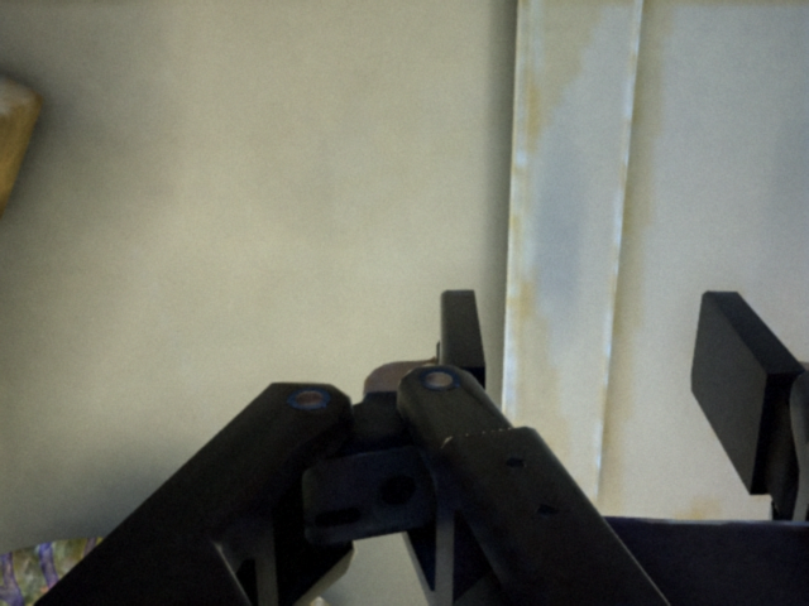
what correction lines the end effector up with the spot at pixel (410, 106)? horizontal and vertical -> Left 3.5 cm and up 3.6 cm
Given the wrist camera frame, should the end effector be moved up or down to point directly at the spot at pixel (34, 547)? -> Down
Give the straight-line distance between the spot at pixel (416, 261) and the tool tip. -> 5.7 cm
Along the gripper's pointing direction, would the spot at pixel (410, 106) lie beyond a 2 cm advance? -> Yes
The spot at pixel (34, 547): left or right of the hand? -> Left
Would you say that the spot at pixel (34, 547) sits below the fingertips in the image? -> Yes
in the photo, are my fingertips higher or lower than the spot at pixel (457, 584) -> Higher
